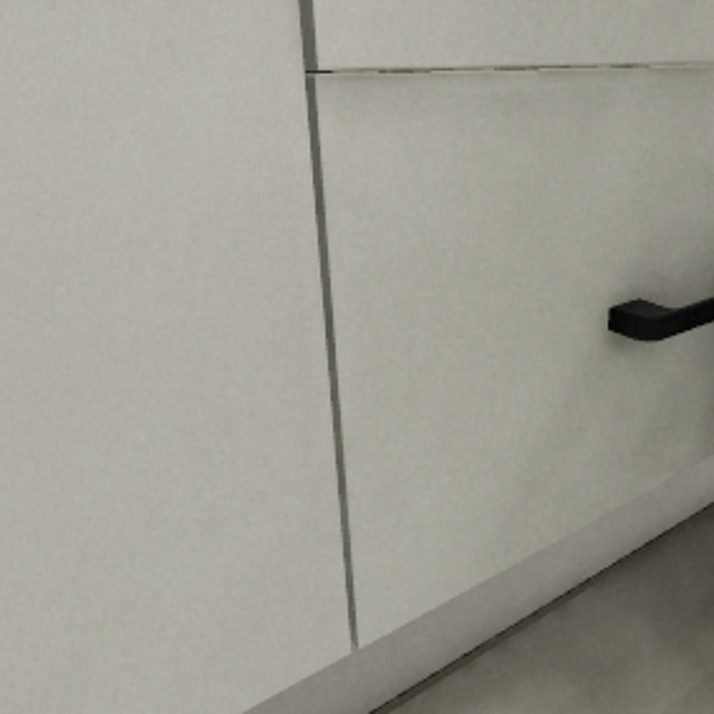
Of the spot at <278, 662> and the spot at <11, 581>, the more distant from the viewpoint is the spot at <278, 662>.
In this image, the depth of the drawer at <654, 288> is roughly 297 mm.
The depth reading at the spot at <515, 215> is 241 mm.
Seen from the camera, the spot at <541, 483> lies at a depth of 302 mm.
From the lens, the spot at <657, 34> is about 241 mm away.
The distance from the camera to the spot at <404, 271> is 226 mm.
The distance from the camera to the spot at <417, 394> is 248 mm.
